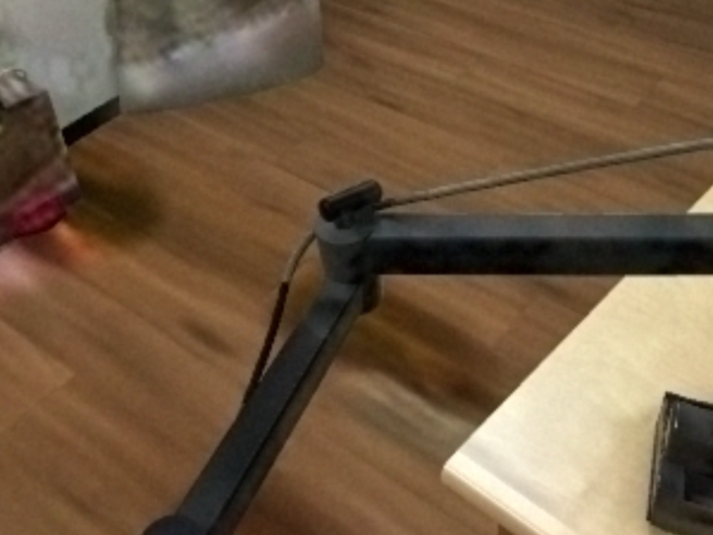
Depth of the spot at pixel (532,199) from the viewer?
217 centimetres or so.
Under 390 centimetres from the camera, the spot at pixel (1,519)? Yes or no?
Yes.
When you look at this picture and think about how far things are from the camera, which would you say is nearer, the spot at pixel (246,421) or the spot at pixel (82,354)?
Looks like the spot at pixel (246,421).
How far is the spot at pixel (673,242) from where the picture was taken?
About 50 centimetres from the camera.
